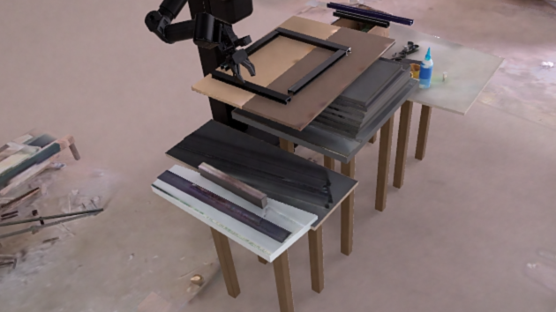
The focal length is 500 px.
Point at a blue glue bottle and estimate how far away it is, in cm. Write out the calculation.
Position in the image: (424, 71)
Endpoints: (423, 88), (427, 56)
Size in the image = √((427 − 423)² + (88 − 56)²) = 32 px
Physical size ≈ 16.5 cm
Distance = focal length × physical size / size in the image = 500 × 16.5 / 32 = 257.8 cm
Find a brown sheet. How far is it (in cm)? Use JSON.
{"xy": [307, 108], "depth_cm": 205.9}
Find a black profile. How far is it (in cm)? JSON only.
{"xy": [268, 92], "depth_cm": 212.7}
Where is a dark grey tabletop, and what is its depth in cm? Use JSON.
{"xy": [297, 197], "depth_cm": 196.6}
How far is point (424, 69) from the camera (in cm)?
243.0
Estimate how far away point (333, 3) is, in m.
2.845
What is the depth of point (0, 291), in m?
2.732
